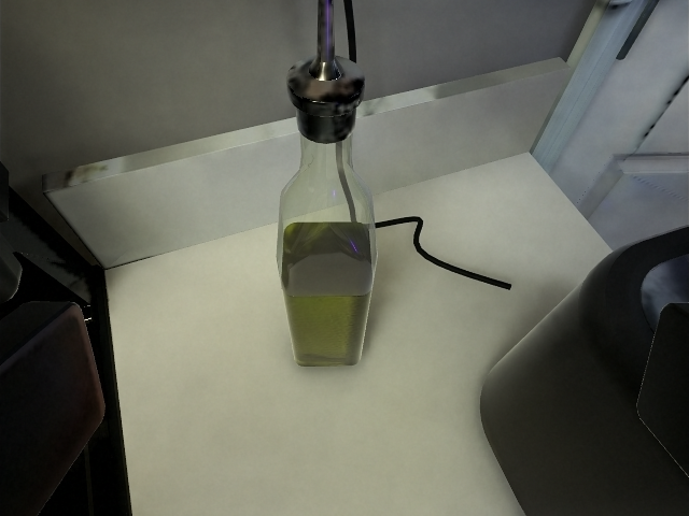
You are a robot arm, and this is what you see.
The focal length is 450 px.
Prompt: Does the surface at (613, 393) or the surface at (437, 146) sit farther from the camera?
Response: The surface at (437, 146)

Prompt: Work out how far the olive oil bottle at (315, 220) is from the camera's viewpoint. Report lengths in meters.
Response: Around 0.225 metres

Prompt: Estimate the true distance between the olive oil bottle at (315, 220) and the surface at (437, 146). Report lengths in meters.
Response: Around 0.278 metres

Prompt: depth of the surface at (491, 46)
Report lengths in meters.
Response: Around 0.429 metres

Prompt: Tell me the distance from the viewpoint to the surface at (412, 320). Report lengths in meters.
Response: Around 0.407 metres

